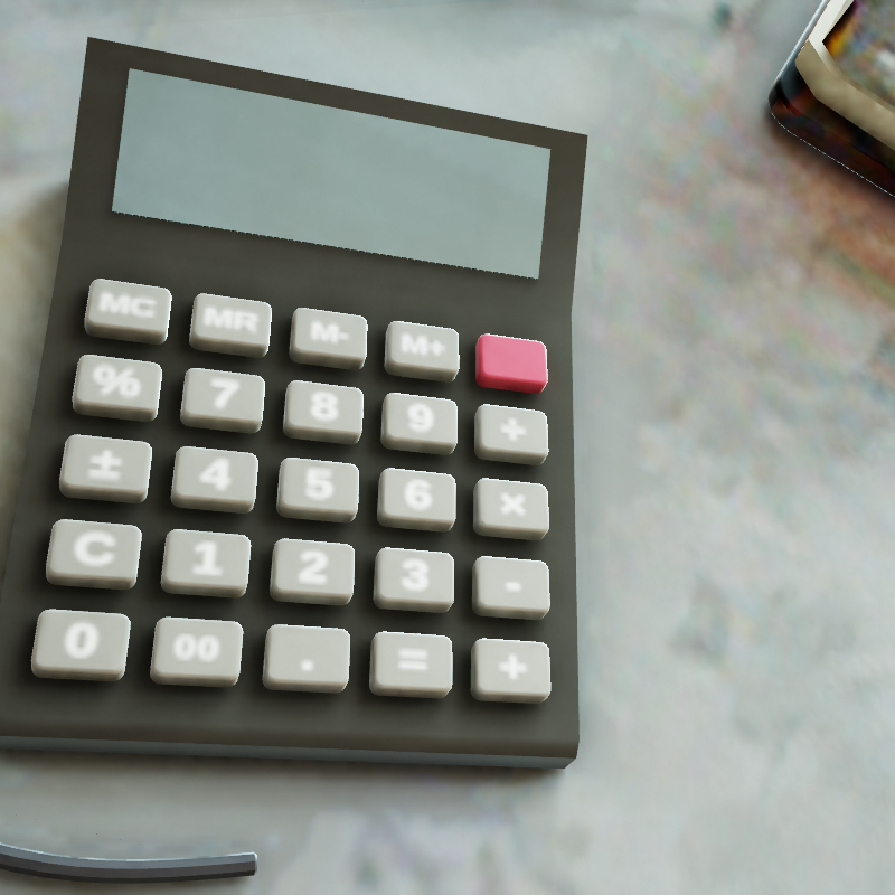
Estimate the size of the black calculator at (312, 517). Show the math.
Physical size ≈ 14.7 cm
Edges: (275, 758), (379, 94)
Size in pixels = √((379 − 275)² + (758 − 94)²) = 672 px
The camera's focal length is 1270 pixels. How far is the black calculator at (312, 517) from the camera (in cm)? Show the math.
Distance from the camera = focal length × physical size / size in pixels = 1270 × 14.7 / 672 = 27.8 cm
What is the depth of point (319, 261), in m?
0.281
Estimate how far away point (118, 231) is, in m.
0.268
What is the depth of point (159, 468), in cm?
25.2
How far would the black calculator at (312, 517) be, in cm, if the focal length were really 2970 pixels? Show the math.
Distance from the camera = focal length × physical size / size in pixels = 2970 × 14.7 / 672 = 65.0 cm
